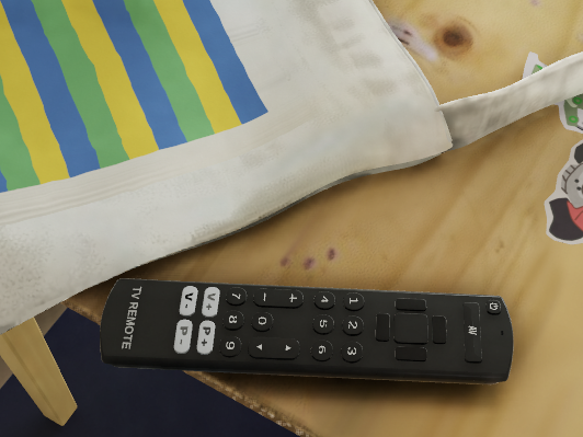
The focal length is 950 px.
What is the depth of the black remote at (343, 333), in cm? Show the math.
Actual size ≈ 15.7 cm
Edges: (100, 322), (513, 341)
Size in the image = √((513 - 100)² + (341 - 322)²) = 413 px
Distance = focal length · actual size / size in the image = 950 · 15.7 / 413 = 36.1 cm
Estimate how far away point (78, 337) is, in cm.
94.3
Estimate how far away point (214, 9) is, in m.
0.457
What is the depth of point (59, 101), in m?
0.429
